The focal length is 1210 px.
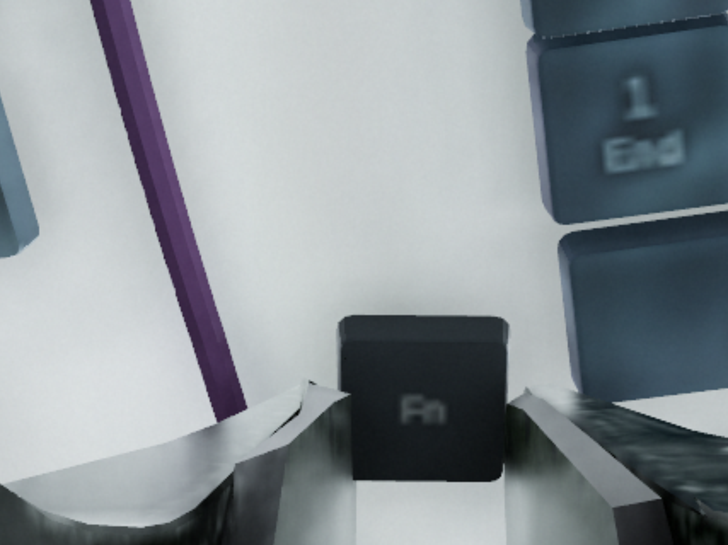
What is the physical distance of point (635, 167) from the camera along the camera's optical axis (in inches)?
3.86

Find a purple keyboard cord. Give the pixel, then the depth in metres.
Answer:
[140, 137], 0.102 metres

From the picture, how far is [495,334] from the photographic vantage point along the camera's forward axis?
0.106 meters

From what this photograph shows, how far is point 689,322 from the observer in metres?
0.103

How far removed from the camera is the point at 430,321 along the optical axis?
4.24 inches

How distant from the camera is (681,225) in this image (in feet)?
0.336

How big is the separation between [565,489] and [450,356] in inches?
1.52

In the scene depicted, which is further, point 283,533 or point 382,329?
point 382,329

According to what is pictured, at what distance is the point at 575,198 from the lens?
0.099m

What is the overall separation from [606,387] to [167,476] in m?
0.055

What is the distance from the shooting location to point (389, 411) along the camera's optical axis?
108 mm

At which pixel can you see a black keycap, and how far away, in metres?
(445, 402), 0.108 metres

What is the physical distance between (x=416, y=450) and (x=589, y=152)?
0.032m

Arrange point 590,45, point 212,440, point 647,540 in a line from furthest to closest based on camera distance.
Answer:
point 590,45 → point 212,440 → point 647,540

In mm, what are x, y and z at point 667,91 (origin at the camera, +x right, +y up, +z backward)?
(24, 14, -95)

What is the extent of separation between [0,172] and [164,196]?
0.013m

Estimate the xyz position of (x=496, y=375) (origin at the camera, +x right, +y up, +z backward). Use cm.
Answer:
(1.2, -0.9, -10.6)

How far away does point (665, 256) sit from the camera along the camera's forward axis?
0.101 m

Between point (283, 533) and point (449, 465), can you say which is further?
point (449, 465)
